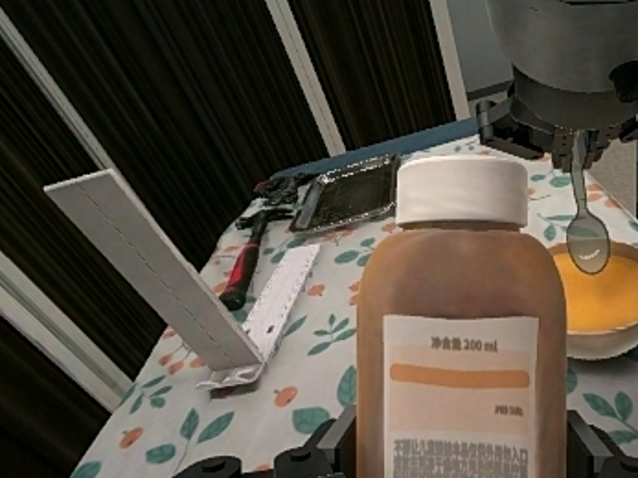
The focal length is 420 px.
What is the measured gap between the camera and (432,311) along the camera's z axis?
0.11 metres

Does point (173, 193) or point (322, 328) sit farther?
point (173, 193)

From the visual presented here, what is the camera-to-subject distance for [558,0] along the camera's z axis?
0.350ft

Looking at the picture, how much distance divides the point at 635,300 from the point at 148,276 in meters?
0.40

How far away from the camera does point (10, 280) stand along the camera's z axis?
550 mm

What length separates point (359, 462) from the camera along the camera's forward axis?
0.12 m

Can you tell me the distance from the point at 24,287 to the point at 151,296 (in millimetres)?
211

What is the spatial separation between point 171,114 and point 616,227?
3.356ft

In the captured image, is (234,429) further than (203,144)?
No

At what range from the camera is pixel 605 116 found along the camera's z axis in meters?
0.16

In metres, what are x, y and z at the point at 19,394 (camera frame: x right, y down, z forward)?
(-0.289, 0.166, 0.531)

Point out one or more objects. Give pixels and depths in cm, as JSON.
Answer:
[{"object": "rectangular tray", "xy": [375, 182], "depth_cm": 78.5}, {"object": "spoon", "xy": [591, 228], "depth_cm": 27.6}, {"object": "stand", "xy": [92, 201], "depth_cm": 37.5}]

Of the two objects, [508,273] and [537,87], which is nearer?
[508,273]

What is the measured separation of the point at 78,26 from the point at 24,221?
1.772 feet

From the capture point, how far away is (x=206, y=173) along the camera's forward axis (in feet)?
3.95

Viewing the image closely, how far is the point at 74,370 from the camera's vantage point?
1.882 feet

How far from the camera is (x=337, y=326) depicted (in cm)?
46.5

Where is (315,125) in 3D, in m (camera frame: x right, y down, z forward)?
(0.034, -0.394, 1.557)
